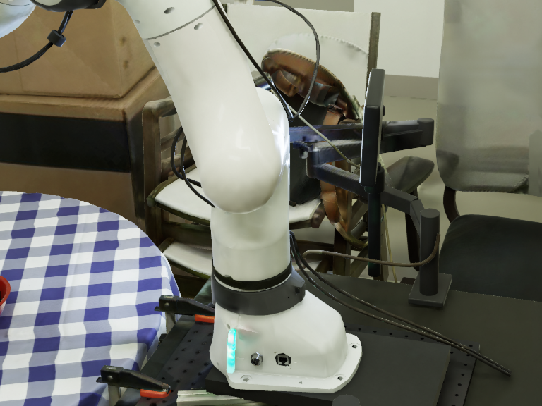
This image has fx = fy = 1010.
[request] Please tell me the depth of point x=75, y=64 as seen from the camera.
A) 8.7 ft
B) 16.6 ft
C) 2.4 ft
D) 4.5 ft
[reply] A
[request] Answer this for the image: the cable near x=329, y=252 closer to the camera than point x=294, y=204?
A) No
B) Yes
[reply] B
[request] 5.5 ft: is point x=171, y=235 farther than that from the camera?
A) Yes
B) No
[reply] A
[request] what is the distance from camera to point x=29, y=173 minus the distance to point x=334, y=330
A) 8.0 ft
B) 14.6 ft
C) 4.4 ft
[reply] C
